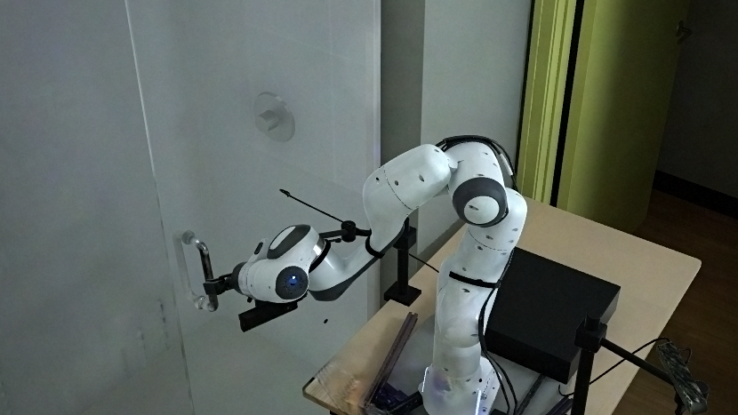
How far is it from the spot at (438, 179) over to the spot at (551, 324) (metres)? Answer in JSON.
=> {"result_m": 0.80}
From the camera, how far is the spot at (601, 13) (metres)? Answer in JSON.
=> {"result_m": 3.02}
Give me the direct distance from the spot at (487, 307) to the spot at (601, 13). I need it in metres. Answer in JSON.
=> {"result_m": 1.38}
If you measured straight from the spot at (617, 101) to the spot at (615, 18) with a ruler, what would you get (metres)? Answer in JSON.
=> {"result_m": 0.40}
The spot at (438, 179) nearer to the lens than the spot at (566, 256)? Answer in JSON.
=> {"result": true}
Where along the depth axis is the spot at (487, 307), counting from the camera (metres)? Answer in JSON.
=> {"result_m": 2.04}
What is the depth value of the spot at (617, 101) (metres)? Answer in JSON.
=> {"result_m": 3.44}
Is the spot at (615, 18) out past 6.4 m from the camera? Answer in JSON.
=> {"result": false}
